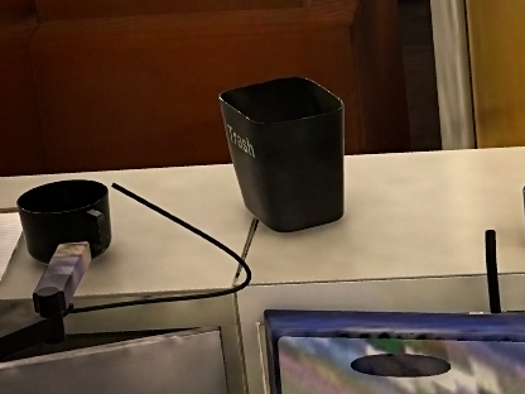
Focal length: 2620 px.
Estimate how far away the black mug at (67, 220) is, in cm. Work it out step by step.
True size ≈ 12.1 cm
Edges: (21, 226), (109, 216)
Size in pixels = √((109 - 21)² + (226 - 216)²) = 89 px
Distance = focal length × true size / size in pixels = 2620 × 12.1 / 89 = 356.2 cm
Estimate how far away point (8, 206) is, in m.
3.853
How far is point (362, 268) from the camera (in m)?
3.525
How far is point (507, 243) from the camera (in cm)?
356.1
